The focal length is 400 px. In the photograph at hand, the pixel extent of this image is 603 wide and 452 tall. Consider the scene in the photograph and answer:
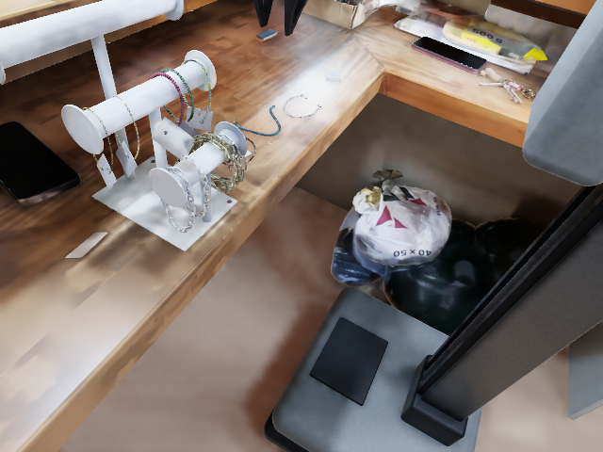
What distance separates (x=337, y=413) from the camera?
3.142 ft

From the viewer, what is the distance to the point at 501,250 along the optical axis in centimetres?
128.5

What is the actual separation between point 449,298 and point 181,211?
3.366 ft

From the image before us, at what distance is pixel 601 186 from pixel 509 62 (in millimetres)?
544

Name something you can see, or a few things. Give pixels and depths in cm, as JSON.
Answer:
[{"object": "white plastic bag", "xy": [391, 229], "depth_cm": 122.8}, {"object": "yellow package", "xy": [469, 26], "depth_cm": 96.7}, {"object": "black phone", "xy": [436, 47], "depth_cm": 91.6}, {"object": "white display stand", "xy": [154, 94], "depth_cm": 37.0}]

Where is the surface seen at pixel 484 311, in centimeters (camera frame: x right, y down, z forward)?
(33.4, 15.5, 72.5)

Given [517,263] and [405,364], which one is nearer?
[517,263]

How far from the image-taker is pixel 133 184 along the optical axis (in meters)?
0.490

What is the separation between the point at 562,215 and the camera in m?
0.581

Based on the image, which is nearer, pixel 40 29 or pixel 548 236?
pixel 40 29

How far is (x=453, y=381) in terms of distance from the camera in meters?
0.822

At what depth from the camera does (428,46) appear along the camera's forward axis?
0.913m

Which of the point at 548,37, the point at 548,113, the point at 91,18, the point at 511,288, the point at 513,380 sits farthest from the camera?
the point at 548,37

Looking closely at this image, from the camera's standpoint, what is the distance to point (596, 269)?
20.66 inches

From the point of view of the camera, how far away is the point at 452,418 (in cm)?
90.6

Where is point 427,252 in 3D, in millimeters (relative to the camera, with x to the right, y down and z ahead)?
(397, 85, 1257)

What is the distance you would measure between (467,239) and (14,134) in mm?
1261

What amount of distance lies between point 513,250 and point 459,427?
2.049ft
